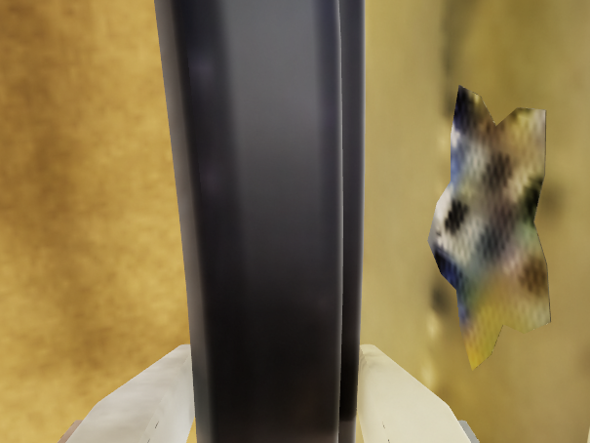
### Length of the straight line joining pixel [328, 125] and pixel [1, 80] (inches)? Leave out the unit.
6.8

### How far into the scene is pixel [177, 45], counting from the camera (inches)? Leave out the unit.
4.4

### Distance from camera: which is greater, pixel [1, 80] or pixel [328, 125]?
pixel [1, 80]

### Give the depth of pixel [247, 298] relative to the camera. Give it in inches. Leave out the unit.
5.0

### Estimate depth: pixel [157, 428]. Give it in inches. Leave out the unit.
4.5

### what depth is pixel [118, 407] at
Give it in inches. Leave out the unit.
4.7

### Report the depth value at pixel [294, 437]. Give it in inches. Leave out the unit.
5.6

### Give me the direct distance from pixel [177, 45] to pixel [118, 407]. Give it in inches. Leave out the unit.
2.5

